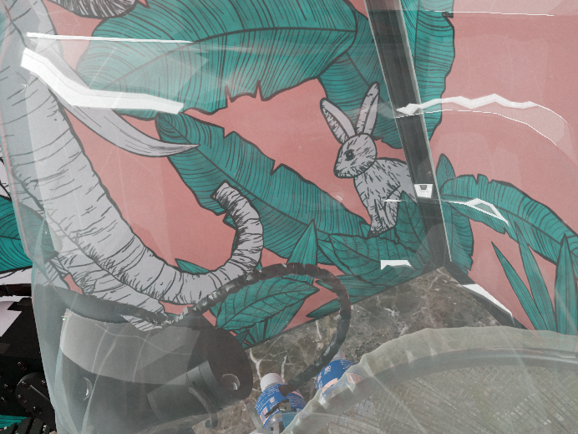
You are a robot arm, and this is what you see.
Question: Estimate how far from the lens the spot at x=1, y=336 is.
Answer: Estimated at 32.6 cm.

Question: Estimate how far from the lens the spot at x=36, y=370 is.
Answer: Estimated at 31.7 cm.

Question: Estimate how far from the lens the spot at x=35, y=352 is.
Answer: Estimated at 31.7 cm.

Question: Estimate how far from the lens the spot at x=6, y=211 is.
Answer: Estimated at 68.0 cm.

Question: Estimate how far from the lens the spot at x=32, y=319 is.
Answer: Estimated at 34.4 cm.

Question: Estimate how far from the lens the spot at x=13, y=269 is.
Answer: Estimated at 71.8 cm.

